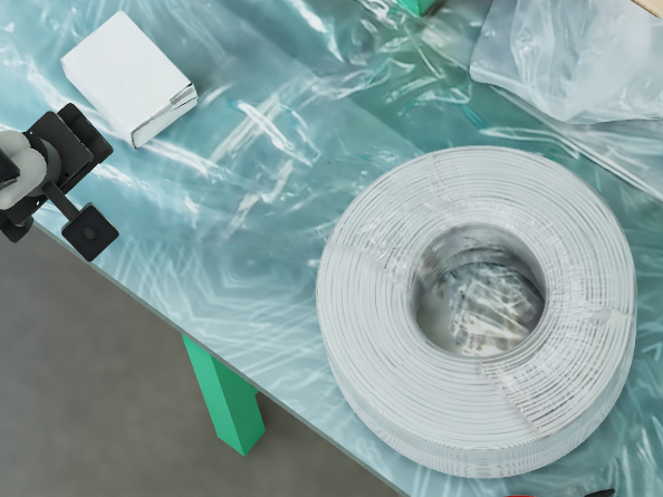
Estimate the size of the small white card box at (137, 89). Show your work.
Real span ~ 12.4 cm
Edge pixels: (88, 36), (170, 124)
Span in the image = sqrt((170 - 88)**2 + (124 - 36)**2) = 120 px
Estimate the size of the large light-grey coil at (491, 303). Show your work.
Real span ~ 31.4 cm
Edge pixels: (316, 303), (637, 303)
Span in the image = 637 - 316 = 321 px
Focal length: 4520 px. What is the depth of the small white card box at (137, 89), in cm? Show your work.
Distance = focal length * real span / span in the image = 4520 * 12.4 / 120 = 467.1 cm
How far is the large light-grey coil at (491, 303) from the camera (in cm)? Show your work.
Distance = focal length * real span / span in the image = 4520 * 31.4 / 321 = 442.1 cm
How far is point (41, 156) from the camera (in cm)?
434.4
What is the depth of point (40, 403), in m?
5.36
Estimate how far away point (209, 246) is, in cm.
462.0
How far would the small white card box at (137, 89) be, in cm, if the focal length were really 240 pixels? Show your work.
Distance = focal length * real span / span in the image = 240 * 12.4 / 120 = 24.8 cm
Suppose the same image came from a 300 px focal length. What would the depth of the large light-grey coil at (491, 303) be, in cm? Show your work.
Distance = focal length * real span / span in the image = 300 * 31.4 / 321 = 29.3 cm
